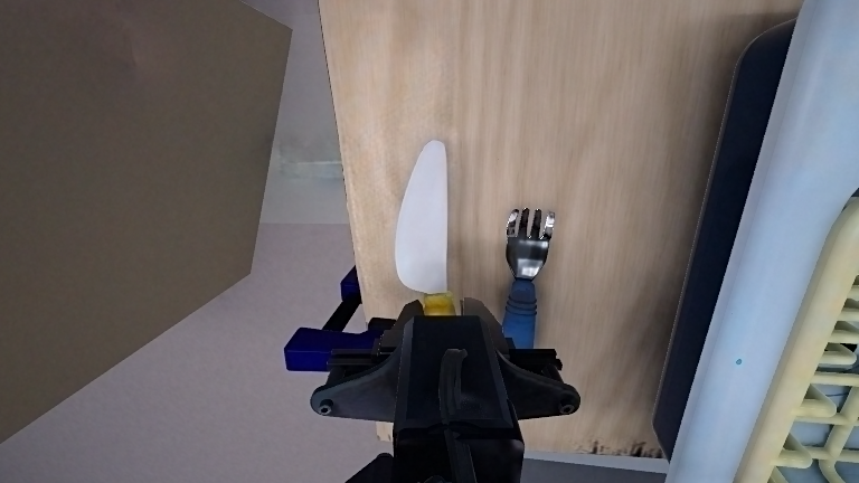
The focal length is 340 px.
(1) Does the blue handled fork lie closer than 27 millimetres to the tips of the claw? Reply YES or NO.
Solution: NO
